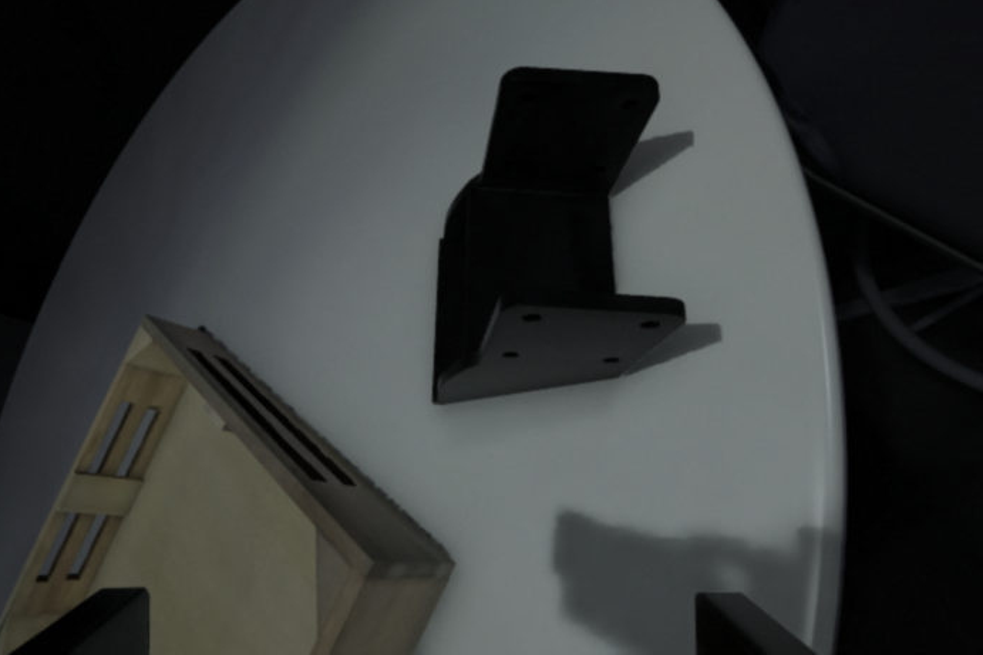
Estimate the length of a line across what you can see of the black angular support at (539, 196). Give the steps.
Physical span ≈ 12.1 cm
Edges: (524, 66), (562, 386)
Span in the image = √((562 − 524)² + (386 − 66)²) = 322 px
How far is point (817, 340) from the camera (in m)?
0.20
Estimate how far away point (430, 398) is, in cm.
30.4
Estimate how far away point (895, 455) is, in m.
1.02
